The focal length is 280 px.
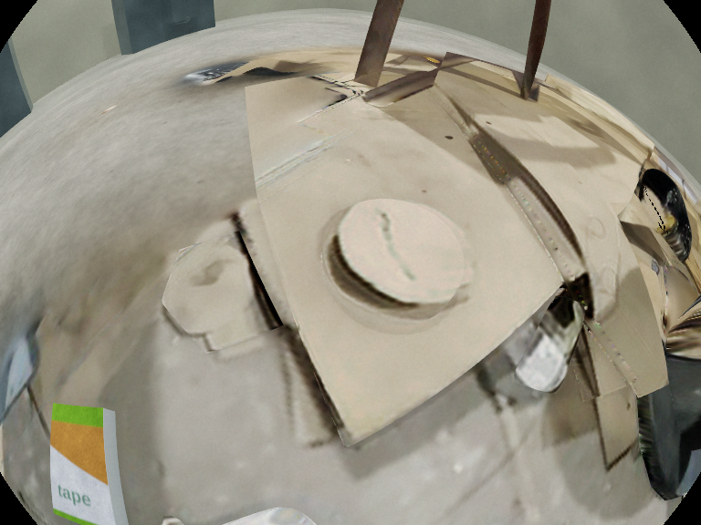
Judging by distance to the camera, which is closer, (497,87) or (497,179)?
(497,179)

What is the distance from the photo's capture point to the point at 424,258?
0.676 ft

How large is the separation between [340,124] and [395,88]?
226 mm

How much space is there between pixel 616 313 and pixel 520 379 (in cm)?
11.5

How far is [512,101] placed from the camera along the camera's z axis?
450 millimetres

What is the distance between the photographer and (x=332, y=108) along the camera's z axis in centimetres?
40.0

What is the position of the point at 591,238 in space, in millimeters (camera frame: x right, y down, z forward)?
(247, -25, 214)

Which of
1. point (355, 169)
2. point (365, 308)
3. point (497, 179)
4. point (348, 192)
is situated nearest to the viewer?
point (365, 308)

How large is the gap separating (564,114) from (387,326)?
2.453 ft

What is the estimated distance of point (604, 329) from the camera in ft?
0.603

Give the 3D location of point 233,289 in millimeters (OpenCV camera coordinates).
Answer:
(-95, 22, 213)

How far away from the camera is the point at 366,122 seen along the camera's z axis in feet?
1.238

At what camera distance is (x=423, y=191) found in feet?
0.945

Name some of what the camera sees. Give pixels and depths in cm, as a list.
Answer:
- beige disc (379, 245): 21.0 cm

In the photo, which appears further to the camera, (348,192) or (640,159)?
(640,159)

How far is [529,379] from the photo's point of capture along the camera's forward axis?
6.95 inches

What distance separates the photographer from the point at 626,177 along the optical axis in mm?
352

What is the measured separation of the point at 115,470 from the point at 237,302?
0.569ft
